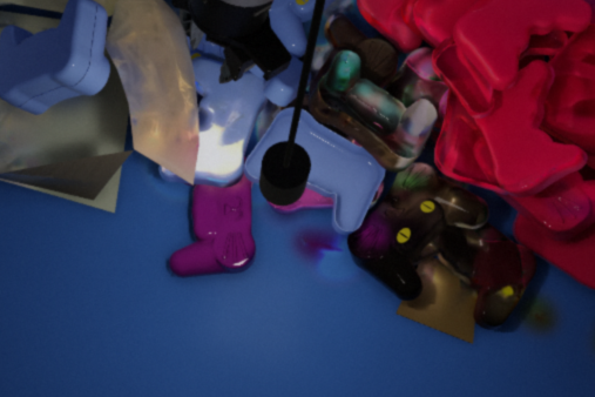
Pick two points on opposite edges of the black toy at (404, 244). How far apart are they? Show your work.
Real size ≈ 11.9 cm
Opposite edges: (376, 279), (453, 183)
Size in the image = √((453 - 376)² + (279 - 183)²) = 123 px
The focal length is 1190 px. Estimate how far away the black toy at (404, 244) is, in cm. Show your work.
Distance = focal length × real size / size in the image = 1190 × 11.9 / 123 = 115.1 cm
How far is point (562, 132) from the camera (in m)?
1.13
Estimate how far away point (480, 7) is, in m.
1.13
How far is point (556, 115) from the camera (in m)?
1.13
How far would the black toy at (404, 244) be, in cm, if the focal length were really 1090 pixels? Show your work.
Distance = focal length × real size / size in the image = 1090 × 11.9 / 123 = 105.5 cm
